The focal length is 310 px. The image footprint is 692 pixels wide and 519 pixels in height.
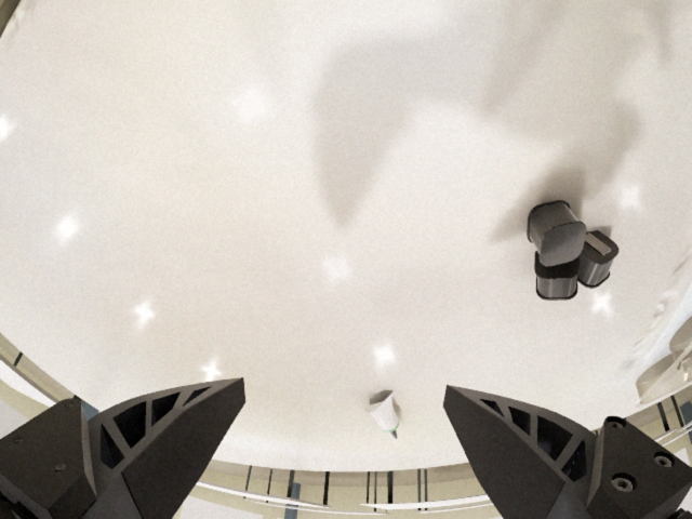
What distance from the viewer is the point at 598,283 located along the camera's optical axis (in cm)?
13.8

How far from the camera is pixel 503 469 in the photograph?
64mm

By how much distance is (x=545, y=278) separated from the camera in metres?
0.14

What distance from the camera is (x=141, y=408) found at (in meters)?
0.07

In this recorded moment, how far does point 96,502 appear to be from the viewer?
0.103 feet

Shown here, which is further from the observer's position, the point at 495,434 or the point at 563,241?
the point at 563,241

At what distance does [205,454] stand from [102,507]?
4.7 centimetres

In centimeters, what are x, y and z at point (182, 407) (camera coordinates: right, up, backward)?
(-4.6, -4.1, -7.2)

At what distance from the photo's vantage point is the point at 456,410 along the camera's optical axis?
0.10m

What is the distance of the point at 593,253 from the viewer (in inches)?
5.25

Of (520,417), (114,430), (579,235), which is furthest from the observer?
(579,235)

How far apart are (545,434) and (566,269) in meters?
0.10

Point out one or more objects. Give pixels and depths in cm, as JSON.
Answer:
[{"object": "dark grey spool", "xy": [553, 249], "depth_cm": 13.1}, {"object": "translucent plastic tray", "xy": [662, 380], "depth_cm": 22.5}]

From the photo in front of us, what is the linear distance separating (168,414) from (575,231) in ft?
0.58

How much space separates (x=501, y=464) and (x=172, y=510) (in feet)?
0.29

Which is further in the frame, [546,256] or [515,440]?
[546,256]

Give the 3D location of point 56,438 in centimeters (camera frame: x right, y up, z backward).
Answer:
(-5.9, -3.6, -3.6)

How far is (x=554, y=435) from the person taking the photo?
0.06 m
